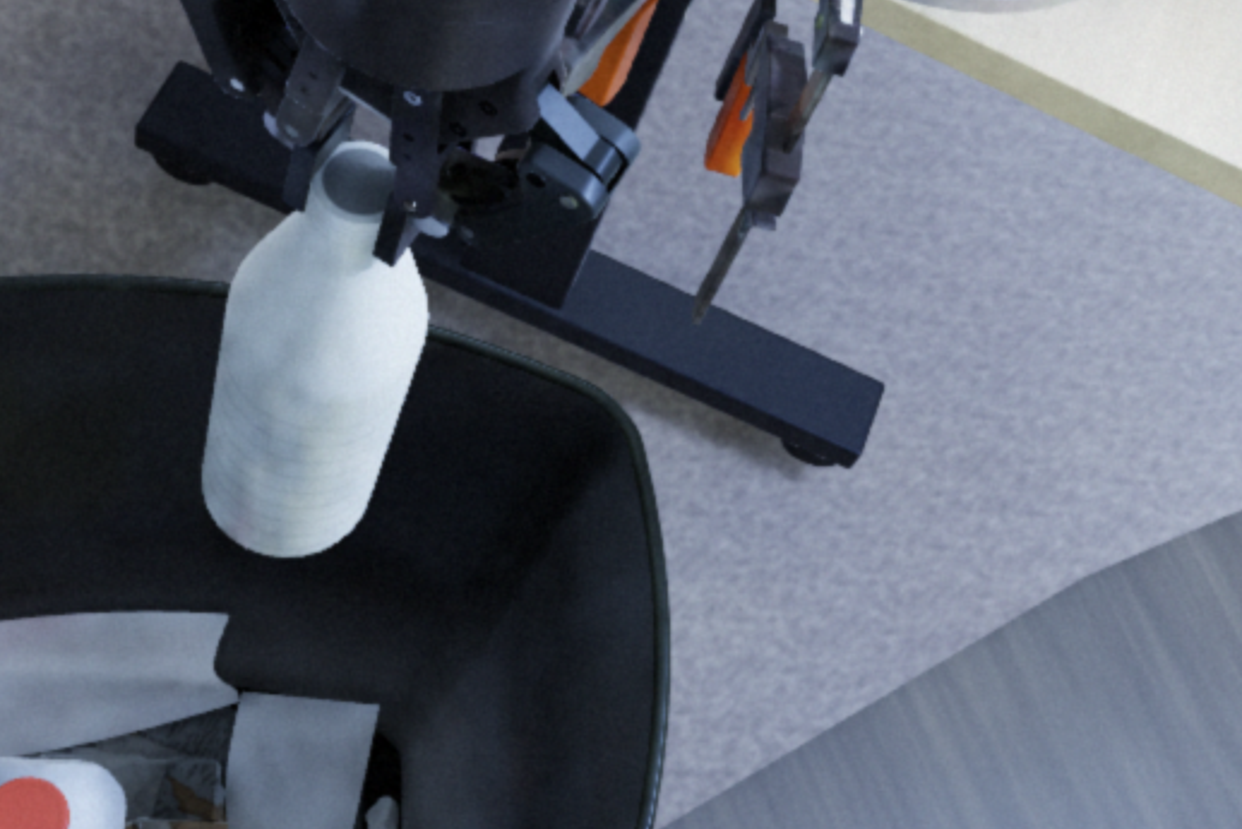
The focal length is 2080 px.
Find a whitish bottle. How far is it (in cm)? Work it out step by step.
Location: (315, 291)
Opposite edges: (221, 334), (415, 363)
Span in pixels = sqrt((415 - 221)^2 + (363 - 334)^2) = 196 px
Actual span: about 6.2 cm
Depth = focal length * actual span / span in pixels = 2080 * 6.2 / 196 = 65.8 cm
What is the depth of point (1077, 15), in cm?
94.8
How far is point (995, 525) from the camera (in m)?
1.67
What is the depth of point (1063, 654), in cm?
163.4
